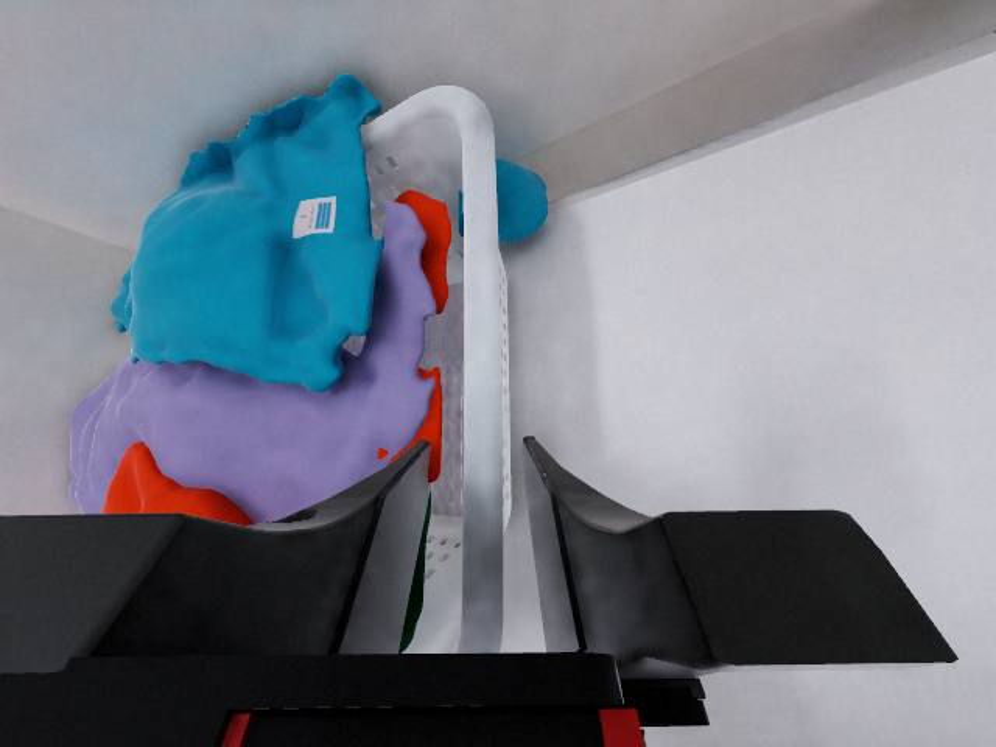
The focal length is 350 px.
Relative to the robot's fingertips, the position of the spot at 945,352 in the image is higher.
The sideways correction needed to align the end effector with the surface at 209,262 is 11.9 cm left.
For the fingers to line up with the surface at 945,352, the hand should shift 18.7 cm right.
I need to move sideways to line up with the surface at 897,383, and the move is 17.4 cm right.
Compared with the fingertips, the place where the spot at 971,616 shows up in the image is lower.
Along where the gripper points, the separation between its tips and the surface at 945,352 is 1.8 cm.
